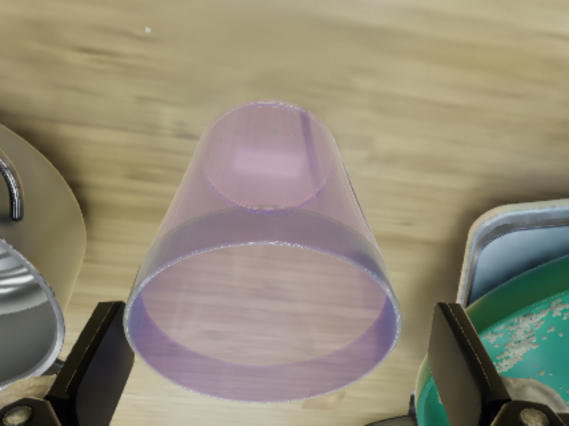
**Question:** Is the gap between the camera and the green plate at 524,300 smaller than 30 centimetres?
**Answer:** Yes.

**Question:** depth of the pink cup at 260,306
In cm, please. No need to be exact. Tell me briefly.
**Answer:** 18 centimetres.

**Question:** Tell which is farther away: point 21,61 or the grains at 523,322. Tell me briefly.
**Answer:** The grains at 523,322 is deeper.

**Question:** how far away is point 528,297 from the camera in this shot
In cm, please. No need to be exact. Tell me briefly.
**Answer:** 18 centimetres from the camera.

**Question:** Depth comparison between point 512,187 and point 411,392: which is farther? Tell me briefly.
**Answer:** Point 411,392, I'd say.

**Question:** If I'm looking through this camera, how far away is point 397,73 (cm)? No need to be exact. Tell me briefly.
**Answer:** Roughly 17 centimetres from the viewpoint.

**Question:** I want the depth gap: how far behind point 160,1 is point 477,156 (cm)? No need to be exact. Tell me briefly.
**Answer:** About 4 centimetres further away.

